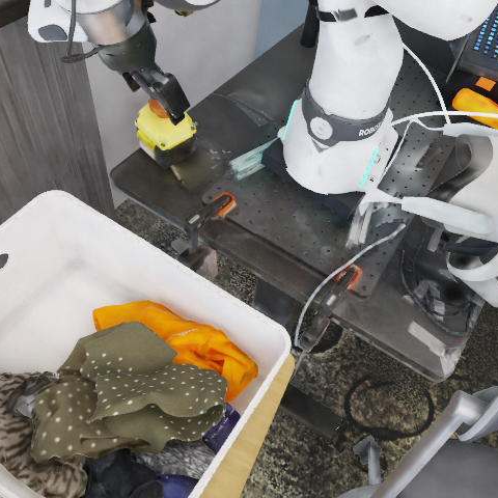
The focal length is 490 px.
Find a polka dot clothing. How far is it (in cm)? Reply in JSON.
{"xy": [171, 404], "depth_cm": 55.7}
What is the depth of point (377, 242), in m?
0.755
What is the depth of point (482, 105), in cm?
91.3
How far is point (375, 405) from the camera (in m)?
1.429
